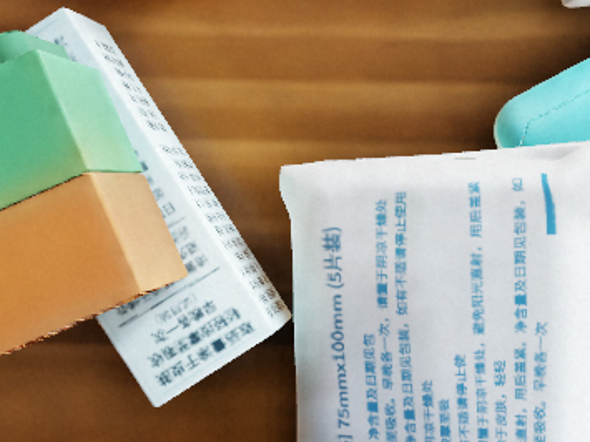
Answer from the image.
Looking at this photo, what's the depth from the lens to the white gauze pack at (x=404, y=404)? It's roughly 0.210 meters from the lens.
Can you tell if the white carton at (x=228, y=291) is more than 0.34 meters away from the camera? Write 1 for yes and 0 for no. 0
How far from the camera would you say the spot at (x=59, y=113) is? It's roughly 0.183 meters from the lens.
